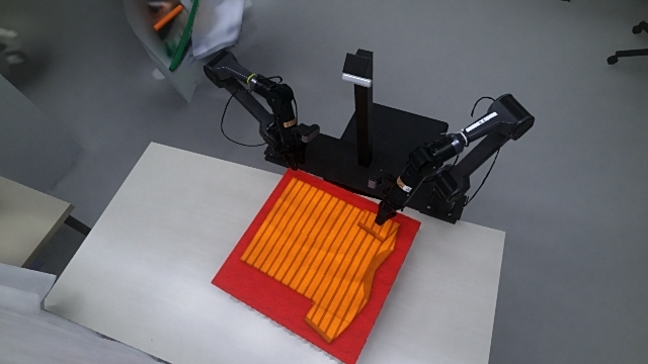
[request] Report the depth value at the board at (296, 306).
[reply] 108.9 cm
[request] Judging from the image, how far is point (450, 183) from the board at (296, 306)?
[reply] 57.5 cm
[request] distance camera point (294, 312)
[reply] 108.1 cm
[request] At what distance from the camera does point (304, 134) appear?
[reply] 111.3 cm
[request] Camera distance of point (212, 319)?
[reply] 119.5 cm
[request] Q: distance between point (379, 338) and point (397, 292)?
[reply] 14.5 cm
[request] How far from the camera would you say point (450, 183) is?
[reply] 114.0 cm
